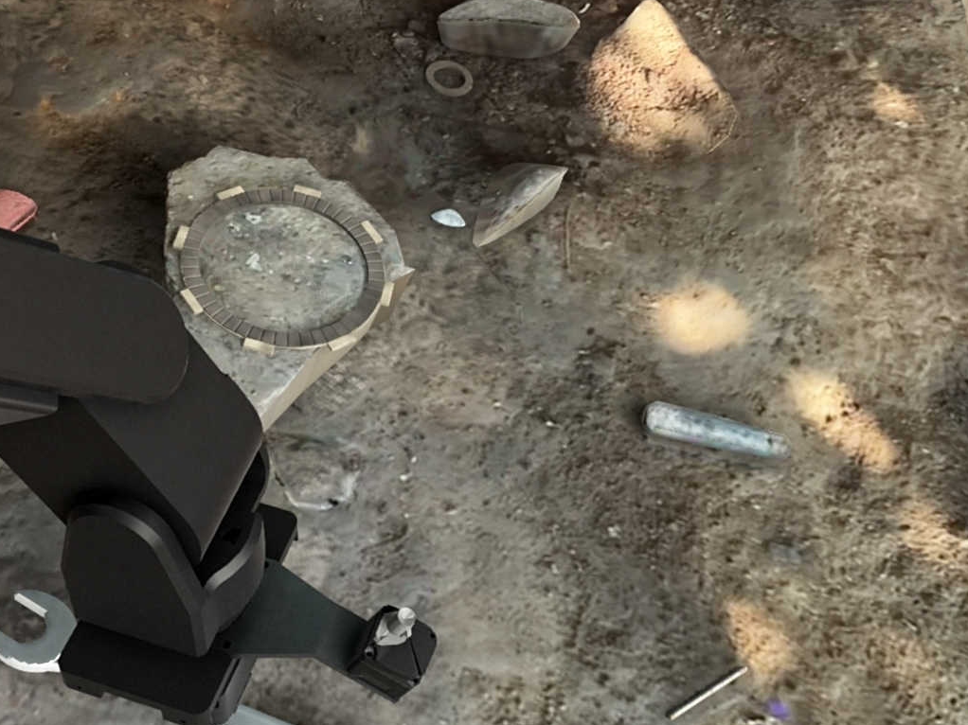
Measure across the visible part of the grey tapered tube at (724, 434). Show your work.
Real span ≈ 8.9 cm
Opposite edges: (643, 414), (790, 451)
Span in the image = √((790 - 643)² + (451 - 414)²) = 152 px
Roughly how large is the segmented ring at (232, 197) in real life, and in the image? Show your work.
Real span ≈ 11.4 cm
Opposite edges: (181, 273), (383, 264)
Span in the image = √((383 - 181)² + (273 - 264)²) = 202 px
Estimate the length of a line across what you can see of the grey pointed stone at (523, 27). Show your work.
Real span ≈ 9.7 cm
Opposite edges: (439, 15), (572, 35)
Span in the image = √((572 - 439)² + (35 - 15)²) = 134 px
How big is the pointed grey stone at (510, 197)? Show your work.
Real span ≈ 6.6 cm
Opposite edges: (475, 224), (553, 165)
Span in the image = √((553 - 475)² + (224 - 165)²) = 98 px
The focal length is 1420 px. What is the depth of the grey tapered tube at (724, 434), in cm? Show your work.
Distance = focal length × real span / span in the image = 1420 × 8.9 / 152 = 83.1 cm
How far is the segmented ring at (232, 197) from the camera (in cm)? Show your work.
Distance = focal length × real span / span in the image = 1420 × 11.4 / 202 = 80.1 cm
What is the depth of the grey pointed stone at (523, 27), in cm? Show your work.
Distance = focal length × real span / span in the image = 1420 × 9.7 / 134 = 102.8 cm
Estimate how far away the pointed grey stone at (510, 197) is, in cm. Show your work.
Distance = focal length × real span / span in the image = 1420 × 6.6 / 98 = 95.6 cm
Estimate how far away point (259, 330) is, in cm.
76.2
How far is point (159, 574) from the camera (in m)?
0.50
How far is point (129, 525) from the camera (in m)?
0.48
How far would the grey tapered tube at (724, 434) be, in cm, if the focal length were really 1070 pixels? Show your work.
Distance = focal length × real span / span in the image = 1070 × 8.9 / 152 = 62.7 cm
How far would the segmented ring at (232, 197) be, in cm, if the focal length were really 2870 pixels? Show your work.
Distance = focal length × real span / span in the image = 2870 × 11.4 / 202 = 162.0 cm
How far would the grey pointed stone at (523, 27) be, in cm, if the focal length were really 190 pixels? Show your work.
Distance = focal length × real span / span in the image = 190 × 9.7 / 134 = 13.8 cm
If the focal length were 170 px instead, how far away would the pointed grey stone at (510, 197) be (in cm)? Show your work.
Distance = focal length × real span / span in the image = 170 × 6.6 / 98 = 11.4 cm
